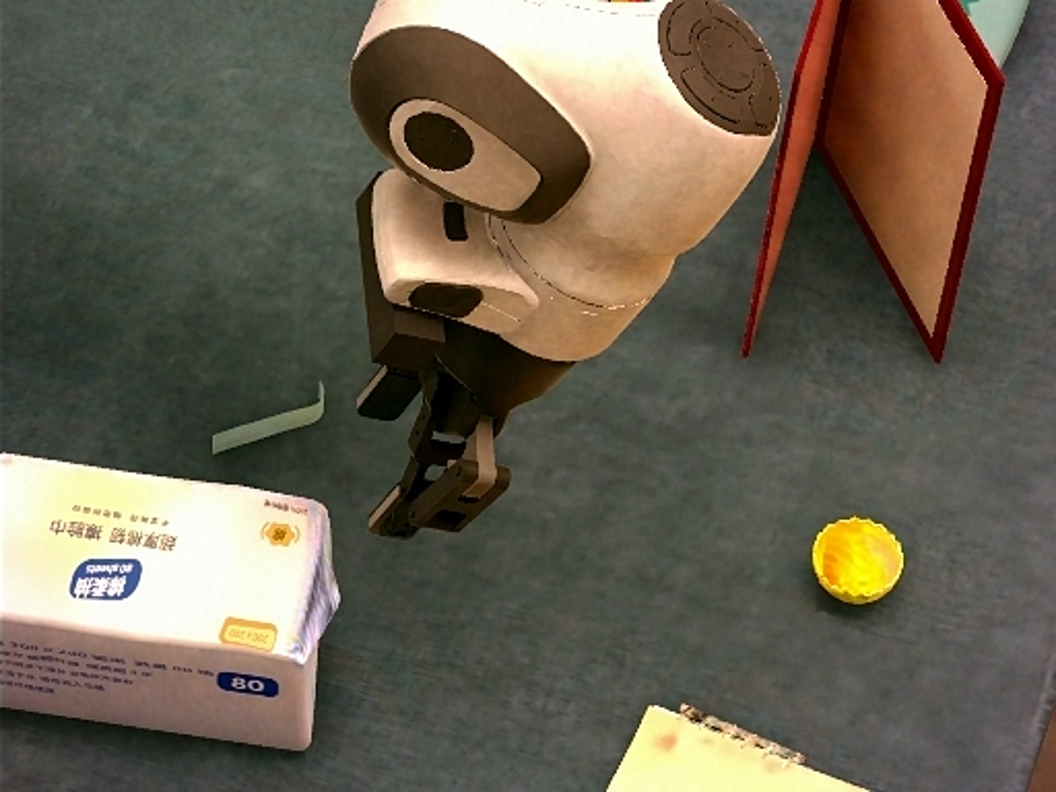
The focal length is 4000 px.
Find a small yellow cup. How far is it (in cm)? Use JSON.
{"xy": [871, 549], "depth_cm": 209.3}
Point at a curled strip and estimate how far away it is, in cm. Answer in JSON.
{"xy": [279, 421], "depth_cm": 211.4}
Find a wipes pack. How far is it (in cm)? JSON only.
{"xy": [85, 638], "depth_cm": 194.7}
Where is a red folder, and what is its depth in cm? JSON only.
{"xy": [883, 147], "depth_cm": 214.4}
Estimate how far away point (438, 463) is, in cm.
189.8
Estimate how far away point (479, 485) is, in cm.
185.8
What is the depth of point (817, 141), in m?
2.242
